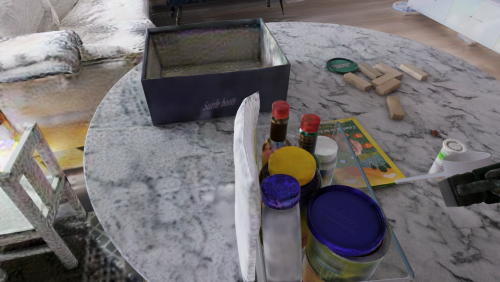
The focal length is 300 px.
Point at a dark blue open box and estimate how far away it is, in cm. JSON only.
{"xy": [229, 54], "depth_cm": 88.1}
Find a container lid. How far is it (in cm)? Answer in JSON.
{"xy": [349, 222], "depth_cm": 33.6}
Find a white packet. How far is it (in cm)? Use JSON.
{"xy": [245, 148], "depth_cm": 27.8}
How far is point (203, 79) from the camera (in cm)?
61.8
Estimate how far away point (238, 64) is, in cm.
87.9
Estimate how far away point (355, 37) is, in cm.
102.4
